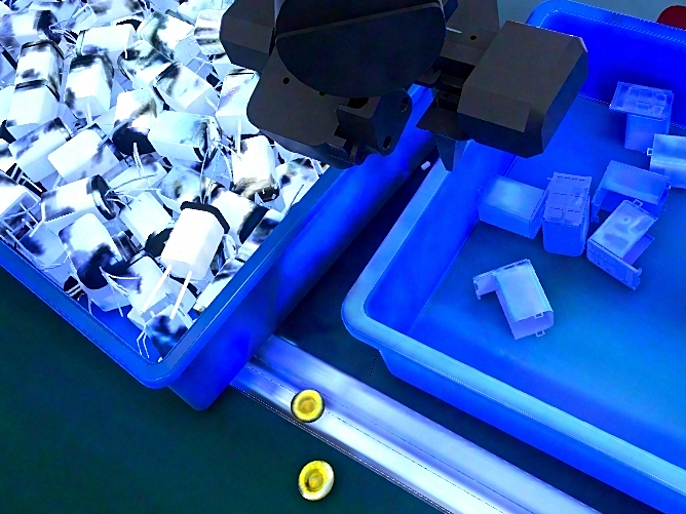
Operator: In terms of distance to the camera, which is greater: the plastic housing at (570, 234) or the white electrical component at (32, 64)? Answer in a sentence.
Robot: Between the plastic housing at (570, 234) and the white electrical component at (32, 64), the object deeper in the scene is the white electrical component.
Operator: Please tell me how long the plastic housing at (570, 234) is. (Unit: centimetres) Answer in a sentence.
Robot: The true length of the plastic housing at (570, 234), not its pixel size, is 5 cm.
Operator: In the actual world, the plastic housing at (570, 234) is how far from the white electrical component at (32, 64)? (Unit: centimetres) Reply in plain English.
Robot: Straight-line distance, the plastic housing at (570, 234) to the white electrical component at (32, 64): 43 cm.
